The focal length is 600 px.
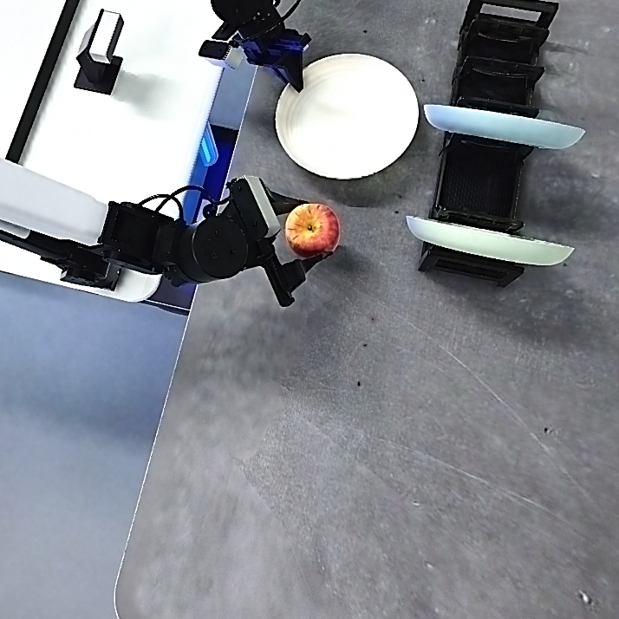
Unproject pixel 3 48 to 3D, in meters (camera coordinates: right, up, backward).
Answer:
(-0.462, 0.393, -0.858)

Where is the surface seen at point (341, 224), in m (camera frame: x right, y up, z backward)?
(0.044, 0.120, -0.846)

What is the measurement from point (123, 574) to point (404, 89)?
741 mm

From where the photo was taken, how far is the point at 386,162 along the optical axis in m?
0.818

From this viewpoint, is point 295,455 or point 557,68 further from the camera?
point 557,68

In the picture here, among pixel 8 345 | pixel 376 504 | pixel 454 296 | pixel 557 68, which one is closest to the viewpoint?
pixel 376 504

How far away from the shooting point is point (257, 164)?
2.837 feet

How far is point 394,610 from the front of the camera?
0.753 metres

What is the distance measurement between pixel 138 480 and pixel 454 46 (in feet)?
3.981

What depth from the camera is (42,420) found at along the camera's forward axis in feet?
5.040

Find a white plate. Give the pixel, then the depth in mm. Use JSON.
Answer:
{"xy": [341, 95], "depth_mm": 856}

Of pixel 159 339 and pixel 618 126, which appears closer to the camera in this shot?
pixel 618 126

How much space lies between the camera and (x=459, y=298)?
0.825m

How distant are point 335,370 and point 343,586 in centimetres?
26.1

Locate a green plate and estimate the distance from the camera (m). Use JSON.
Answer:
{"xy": [426, 231], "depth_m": 0.689}

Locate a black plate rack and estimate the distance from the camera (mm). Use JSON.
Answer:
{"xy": [512, 51], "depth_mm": 884}

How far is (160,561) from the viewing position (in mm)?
763

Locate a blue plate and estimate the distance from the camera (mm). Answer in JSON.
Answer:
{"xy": [504, 132], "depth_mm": 688}

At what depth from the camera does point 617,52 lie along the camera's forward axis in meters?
0.894

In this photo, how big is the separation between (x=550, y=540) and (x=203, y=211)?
101.3 centimetres

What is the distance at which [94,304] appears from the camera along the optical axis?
1593mm
